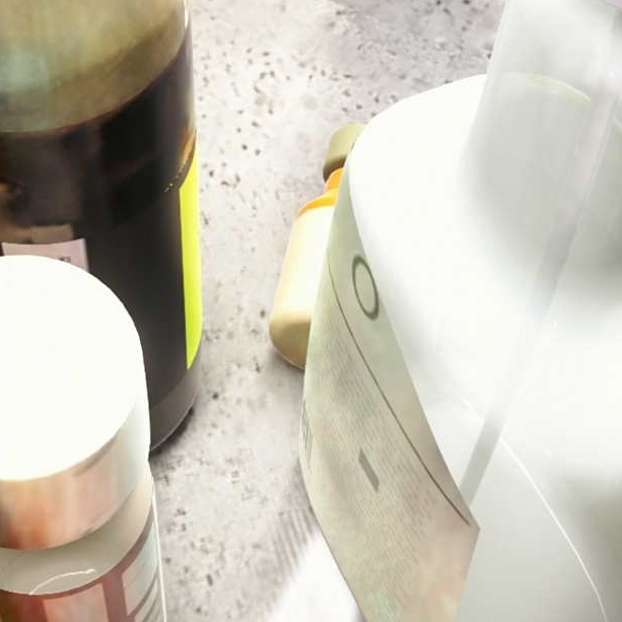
Taking depth into account, the point at (36, 603) and the point at (111, 364) are 61 millimeters apart.
From the viewpoint of this photo, the point at (87, 462) is 272 millimeters away.
The point at (375, 570) appears at a camera distance of 359 millimeters.
The scene depth at the point at (26, 127) is 292 millimeters.
The point at (13, 464) has a depth from the camera of 268 millimeters.
The z-distance from the camera to the point at (111, 364) is 279 millimeters.
